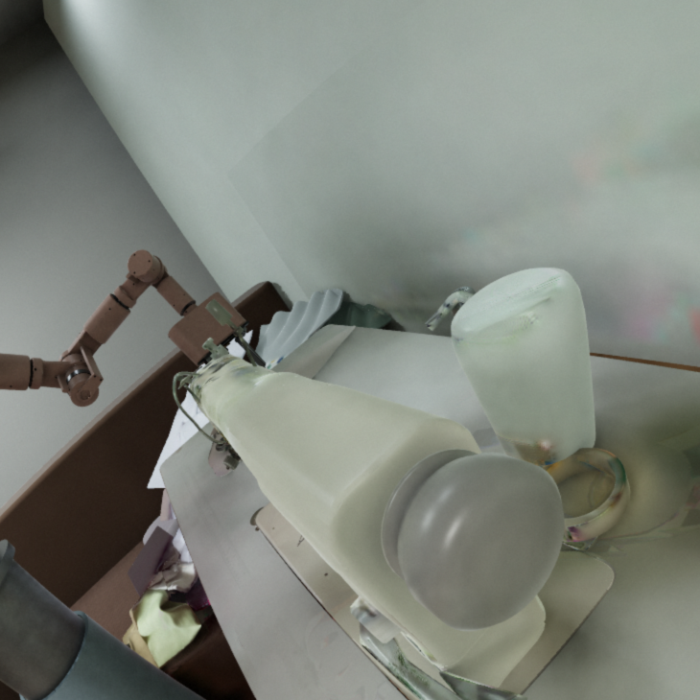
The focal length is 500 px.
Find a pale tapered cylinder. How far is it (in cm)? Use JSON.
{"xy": [530, 393], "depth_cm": 39.8}
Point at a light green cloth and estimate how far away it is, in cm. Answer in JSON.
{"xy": [168, 626], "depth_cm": 111.0}
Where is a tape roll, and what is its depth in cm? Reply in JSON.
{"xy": [594, 458], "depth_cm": 43.3}
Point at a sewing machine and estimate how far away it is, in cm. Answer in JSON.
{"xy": [441, 579], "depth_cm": 18.5}
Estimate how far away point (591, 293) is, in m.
0.799
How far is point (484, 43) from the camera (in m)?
0.591
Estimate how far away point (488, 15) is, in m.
0.549
